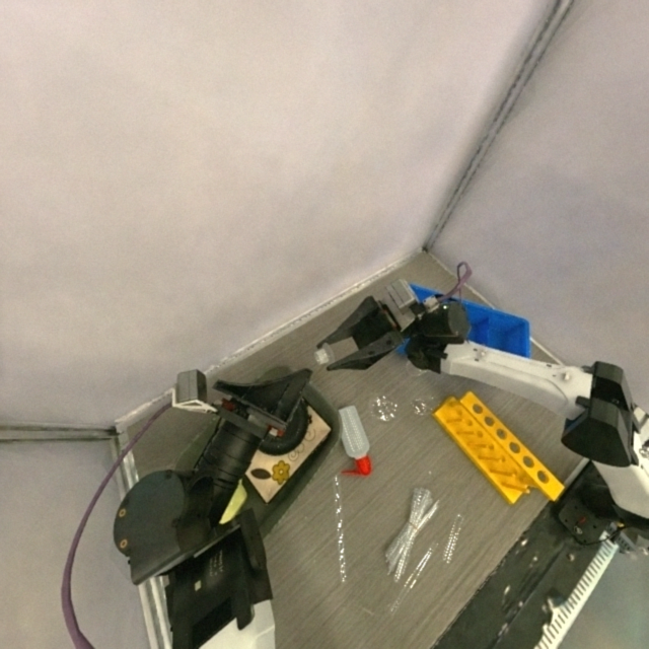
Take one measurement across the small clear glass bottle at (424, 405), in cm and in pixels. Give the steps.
Physical size ~ 7.1 cm
Edges: (410, 405), (437, 405)
Size in the image = 437 - 410 = 27 px
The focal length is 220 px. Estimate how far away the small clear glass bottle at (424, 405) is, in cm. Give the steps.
Depth = focal length * physical size / size in the image = 220 * 7.1 / 27 = 57.9 cm
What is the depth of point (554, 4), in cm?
38.4
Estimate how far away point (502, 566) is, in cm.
45.0
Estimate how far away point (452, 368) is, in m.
0.40
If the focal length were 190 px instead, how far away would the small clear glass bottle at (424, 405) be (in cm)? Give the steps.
Depth = focal length * physical size / size in the image = 190 * 7.1 / 27 = 50.0 cm
